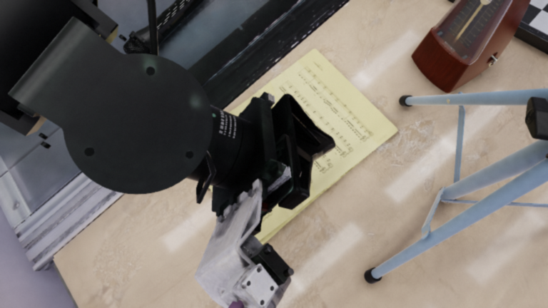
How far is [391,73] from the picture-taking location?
1.744ft

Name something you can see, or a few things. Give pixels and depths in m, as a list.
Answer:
- light blue music stand [528, 166]: 0.258 m
- yellow sheet music [274, 232]: 0.479 m
- brown wooden metronome [449, 80]: 0.483 m

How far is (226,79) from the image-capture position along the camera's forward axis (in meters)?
0.579

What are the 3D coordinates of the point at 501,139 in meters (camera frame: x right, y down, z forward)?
(0.344, -0.022, 0.471)

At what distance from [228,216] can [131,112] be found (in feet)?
0.393

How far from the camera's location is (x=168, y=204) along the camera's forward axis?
0.525m

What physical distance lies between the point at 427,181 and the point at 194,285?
389 millimetres

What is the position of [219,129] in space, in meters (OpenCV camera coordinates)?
(-0.037, -0.017, 0.209)

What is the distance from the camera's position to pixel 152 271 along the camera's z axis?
0.496 meters

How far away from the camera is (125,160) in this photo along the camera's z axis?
12.3 cm

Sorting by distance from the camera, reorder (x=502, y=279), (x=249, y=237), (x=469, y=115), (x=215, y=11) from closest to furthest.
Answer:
(x=249, y=237) < (x=502, y=279) < (x=469, y=115) < (x=215, y=11)

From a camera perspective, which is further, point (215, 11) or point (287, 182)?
point (215, 11)

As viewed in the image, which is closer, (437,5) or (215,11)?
(437,5)

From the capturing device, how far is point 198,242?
498 mm

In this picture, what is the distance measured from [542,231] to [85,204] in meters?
0.710

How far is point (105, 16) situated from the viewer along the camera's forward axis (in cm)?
17.7

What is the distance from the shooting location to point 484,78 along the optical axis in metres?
0.503

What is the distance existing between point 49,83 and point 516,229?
54.1 centimetres
